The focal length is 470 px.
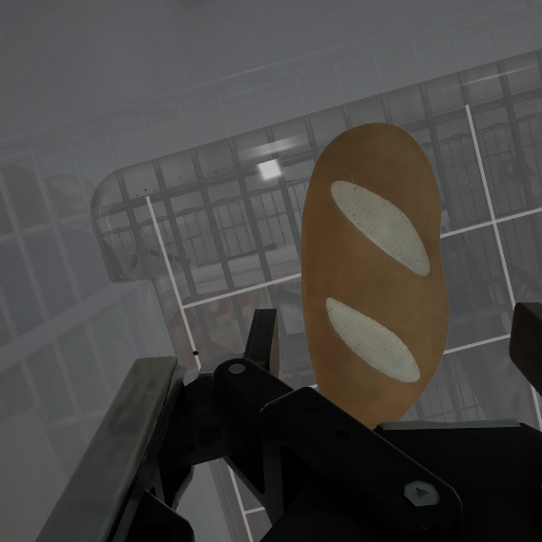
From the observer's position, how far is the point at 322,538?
7.0 centimetres

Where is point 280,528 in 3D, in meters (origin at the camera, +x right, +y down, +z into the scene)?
(0.002, 0.041, 0.073)

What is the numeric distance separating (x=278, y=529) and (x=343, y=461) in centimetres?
1.5

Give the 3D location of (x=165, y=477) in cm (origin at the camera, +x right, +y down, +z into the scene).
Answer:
(-2.5, 5.0, 11.3)

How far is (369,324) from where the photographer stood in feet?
0.61

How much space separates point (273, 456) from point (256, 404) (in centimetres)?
1.1

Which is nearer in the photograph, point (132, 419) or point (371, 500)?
point (371, 500)

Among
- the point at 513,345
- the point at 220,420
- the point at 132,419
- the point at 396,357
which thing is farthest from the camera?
the point at 396,357

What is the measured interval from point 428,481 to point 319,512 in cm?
1.8

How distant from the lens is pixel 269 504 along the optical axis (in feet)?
0.34

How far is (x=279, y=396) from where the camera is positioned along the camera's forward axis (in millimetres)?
103

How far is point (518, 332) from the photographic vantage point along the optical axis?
0.15 meters

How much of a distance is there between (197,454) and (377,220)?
0.11m

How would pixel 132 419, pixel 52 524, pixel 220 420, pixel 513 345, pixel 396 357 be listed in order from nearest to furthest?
pixel 52 524
pixel 132 419
pixel 220 420
pixel 513 345
pixel 396 357

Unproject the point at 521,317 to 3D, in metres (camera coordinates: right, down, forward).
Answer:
(0.083, 0.015, 0.147)

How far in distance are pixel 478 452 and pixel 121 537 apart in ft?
0.21

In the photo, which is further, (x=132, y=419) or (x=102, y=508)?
(x=132, y=419)

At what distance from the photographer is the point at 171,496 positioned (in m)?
0.11

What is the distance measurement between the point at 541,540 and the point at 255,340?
8.5 centimetres

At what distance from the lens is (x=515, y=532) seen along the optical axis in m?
0.07

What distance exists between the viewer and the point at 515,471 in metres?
0.08

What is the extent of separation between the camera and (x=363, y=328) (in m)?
0.19
